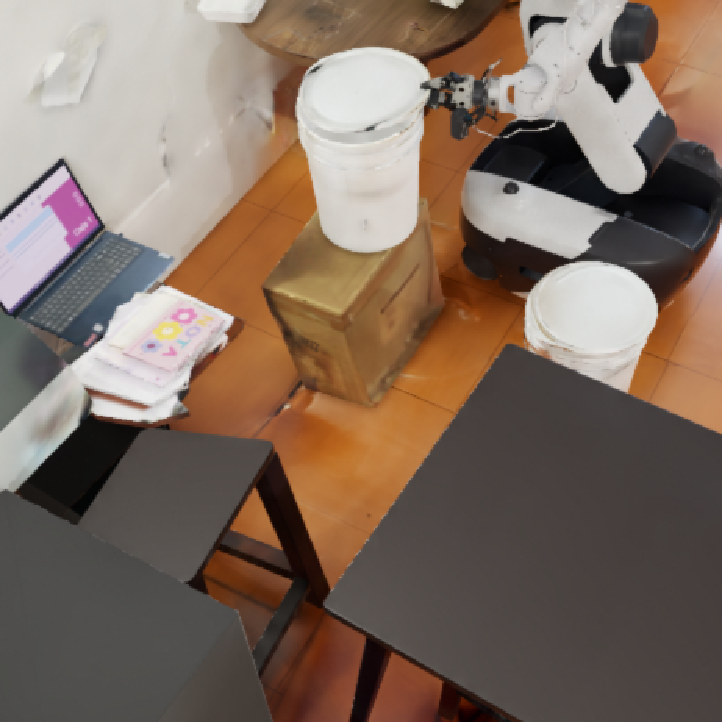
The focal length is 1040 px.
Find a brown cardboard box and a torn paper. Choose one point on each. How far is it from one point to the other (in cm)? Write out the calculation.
Brown cardboard box: at (364, 305), depth ≈ 268.4 cm
Torn paper: at (78, 66), depth ≈ 257.7 cm
Offset across the image ≈ 92.2 cm
Depth offset = 268.4 - 257.7 = 10.7 cm
Distance = √(offset across the image² + depth offset²) = √(92.2² + 10.7²) = 92.8 cm
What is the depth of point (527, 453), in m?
1.910
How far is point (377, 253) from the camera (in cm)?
269.6
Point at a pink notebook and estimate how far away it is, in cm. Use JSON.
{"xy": [185, 322], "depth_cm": 249.7}
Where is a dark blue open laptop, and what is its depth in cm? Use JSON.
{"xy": [39, 252], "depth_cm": 263.8}
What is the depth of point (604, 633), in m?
1.686
